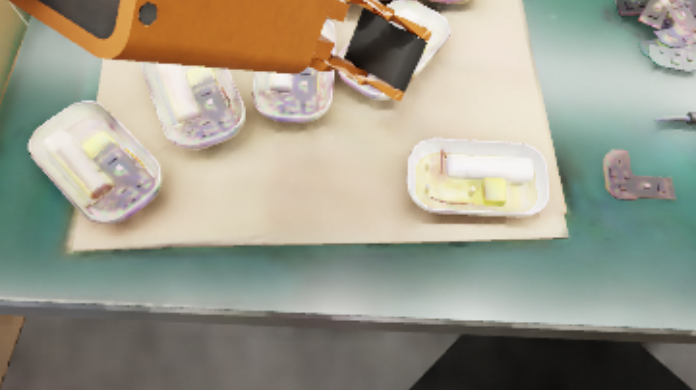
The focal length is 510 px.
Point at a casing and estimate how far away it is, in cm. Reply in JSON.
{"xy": [99, 161], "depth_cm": 30.4}
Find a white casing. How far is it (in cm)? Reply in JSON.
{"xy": [480, 165], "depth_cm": 31.8}
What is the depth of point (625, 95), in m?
0.366
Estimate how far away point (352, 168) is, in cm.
32.6
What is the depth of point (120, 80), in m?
0.342
